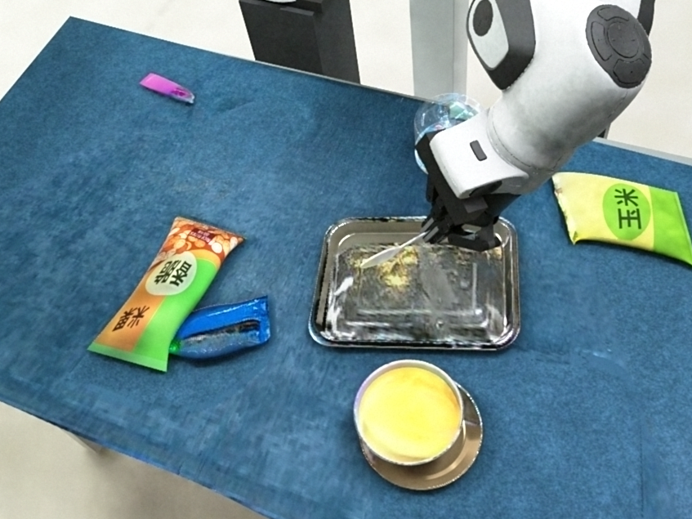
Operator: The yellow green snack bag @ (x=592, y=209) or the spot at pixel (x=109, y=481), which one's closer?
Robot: The nearer one is the yellow green snack bag @ (x=592, y=209).
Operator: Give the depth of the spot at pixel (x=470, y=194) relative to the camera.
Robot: Estimated at 72.5cm.
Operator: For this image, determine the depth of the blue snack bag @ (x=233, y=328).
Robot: I'd estimate 97.5cm.
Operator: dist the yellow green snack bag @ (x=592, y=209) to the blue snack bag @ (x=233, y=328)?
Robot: approx 48.4cm
